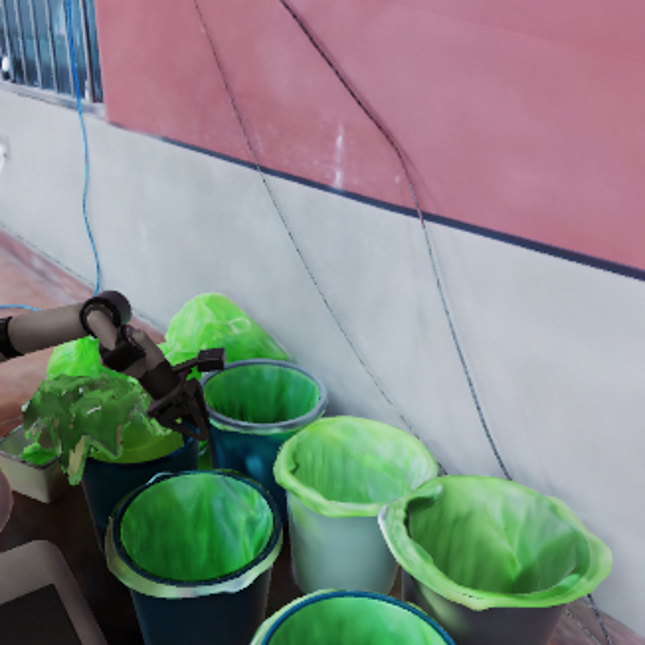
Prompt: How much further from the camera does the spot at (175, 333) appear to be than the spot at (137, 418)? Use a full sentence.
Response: Taking the spot at (137, 418) as the reference, the spot at (175, 333) is farther away by 17.4 inches.

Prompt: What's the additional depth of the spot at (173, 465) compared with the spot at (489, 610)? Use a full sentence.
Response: Relative to the spot at (489, 610), the spot at (173, 465) is further back by 10.6 inches.

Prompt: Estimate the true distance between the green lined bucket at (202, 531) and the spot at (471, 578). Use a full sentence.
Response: Between the green lined bucket at (202, 531) and the spot at (471, 578), the distance is 18.4 inches.

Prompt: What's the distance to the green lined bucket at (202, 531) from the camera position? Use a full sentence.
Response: The green lined bucket at (202, 531) sits 44.1 inches from the camera.

